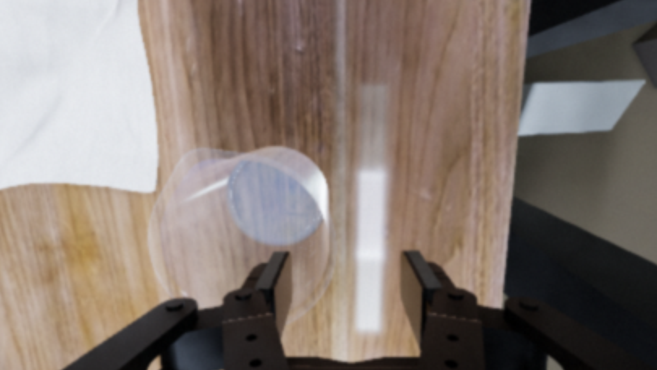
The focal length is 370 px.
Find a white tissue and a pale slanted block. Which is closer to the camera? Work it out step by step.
White tissue: at (54, 52), depth: about 22.2 cm
Pale slanted block: at (594, 99), depth: about 75.1 cm
Comparison: 22.2 < 75.1
Answer: white tissue
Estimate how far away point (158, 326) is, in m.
0.094
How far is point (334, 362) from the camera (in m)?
0.082
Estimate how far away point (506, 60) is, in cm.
22.0
